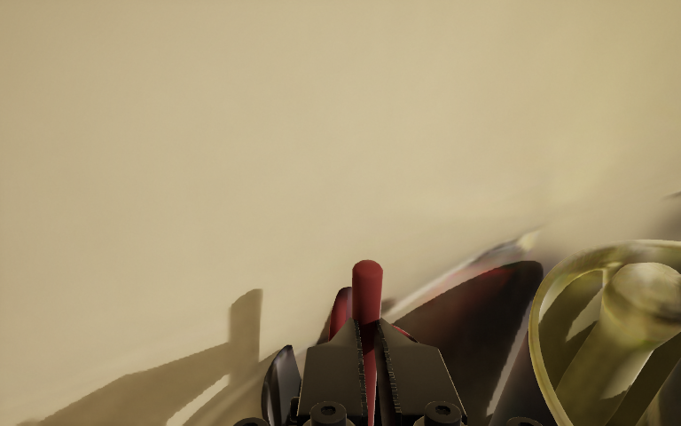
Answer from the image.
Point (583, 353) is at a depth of 21cm.
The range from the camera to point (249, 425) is 8cm.
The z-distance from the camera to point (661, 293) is 17cm.
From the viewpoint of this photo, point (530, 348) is 15cm away.
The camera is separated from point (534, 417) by 15cm.
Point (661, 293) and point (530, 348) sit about 6cm from each other.
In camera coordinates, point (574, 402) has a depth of 22cm.
